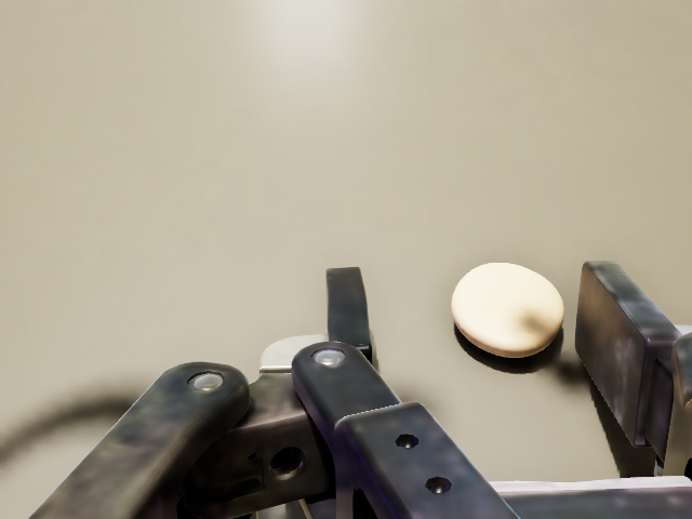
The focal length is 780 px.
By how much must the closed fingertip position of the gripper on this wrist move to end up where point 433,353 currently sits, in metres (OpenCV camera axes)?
(-0.007, 0.011, 0.002)

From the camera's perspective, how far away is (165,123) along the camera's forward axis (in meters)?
0.23

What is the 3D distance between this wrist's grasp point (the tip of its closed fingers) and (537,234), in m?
0.04

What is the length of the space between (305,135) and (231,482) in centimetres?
12.4

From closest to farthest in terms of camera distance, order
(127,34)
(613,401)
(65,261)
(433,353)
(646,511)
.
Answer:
(646,511) < (613,401) < (433,353) < (65,261) < (127,34)

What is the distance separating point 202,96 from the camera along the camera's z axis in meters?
0.23

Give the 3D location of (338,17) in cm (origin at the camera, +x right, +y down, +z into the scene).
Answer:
(-0.2, -8.0, 26.0)

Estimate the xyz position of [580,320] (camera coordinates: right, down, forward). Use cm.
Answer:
(5.0, 1.3, 16.8)

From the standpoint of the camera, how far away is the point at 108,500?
0.301ft

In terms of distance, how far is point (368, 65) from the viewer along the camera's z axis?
243mm

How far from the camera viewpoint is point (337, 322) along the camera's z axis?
0.458 feet

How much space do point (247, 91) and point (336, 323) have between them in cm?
11.8

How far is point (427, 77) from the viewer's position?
0.24m

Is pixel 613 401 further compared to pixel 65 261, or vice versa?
pixel 65 261

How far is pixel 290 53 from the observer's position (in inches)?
9.76

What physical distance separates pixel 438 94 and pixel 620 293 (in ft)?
0.34

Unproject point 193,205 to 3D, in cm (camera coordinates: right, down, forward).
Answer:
(-4.0, -1.4, 20.5)

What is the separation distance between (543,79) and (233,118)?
0.09 metres

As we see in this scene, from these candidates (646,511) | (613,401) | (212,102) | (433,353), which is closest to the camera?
(646,511)

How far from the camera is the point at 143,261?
0.633ft

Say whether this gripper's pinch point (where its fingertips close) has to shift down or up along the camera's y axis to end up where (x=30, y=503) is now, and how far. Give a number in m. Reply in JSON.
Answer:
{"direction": "down", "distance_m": 0.038}

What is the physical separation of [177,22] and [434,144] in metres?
0.10

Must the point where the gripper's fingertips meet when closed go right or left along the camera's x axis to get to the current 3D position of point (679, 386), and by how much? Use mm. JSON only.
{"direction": "right", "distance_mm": 23}

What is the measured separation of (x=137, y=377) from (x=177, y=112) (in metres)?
0.09

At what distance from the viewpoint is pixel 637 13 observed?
25.7cm

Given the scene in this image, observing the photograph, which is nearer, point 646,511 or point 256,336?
point 646,511

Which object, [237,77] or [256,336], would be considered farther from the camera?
[237,77]
